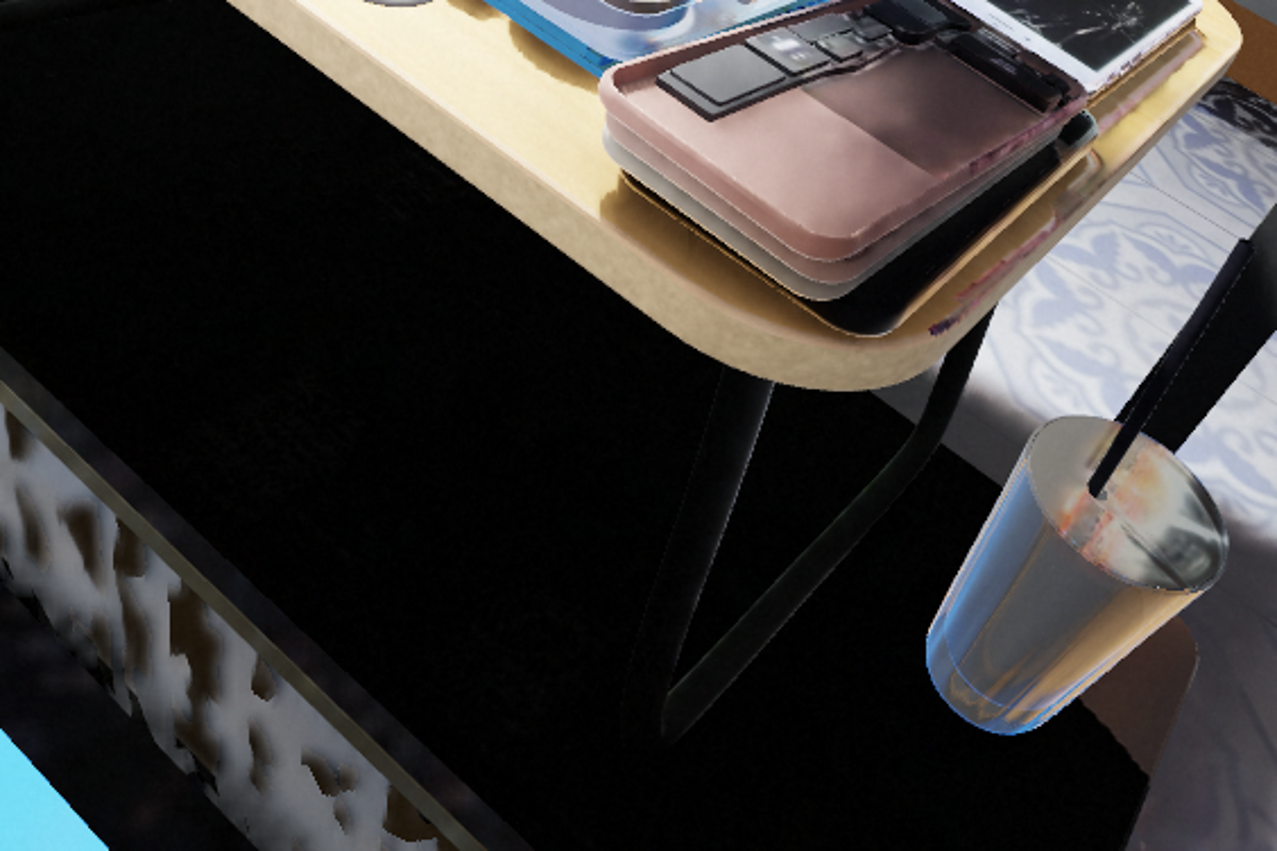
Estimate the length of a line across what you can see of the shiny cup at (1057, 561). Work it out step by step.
True span ≈ 14.8 cm
Endpoints: (928, 668), (1181, 460)
Span in pixels = sqrt((1181 - 928)^2 + (668 - 460)^2) = 328 px
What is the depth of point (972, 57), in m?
0.30
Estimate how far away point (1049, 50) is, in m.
0.36
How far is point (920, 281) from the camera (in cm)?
24.5
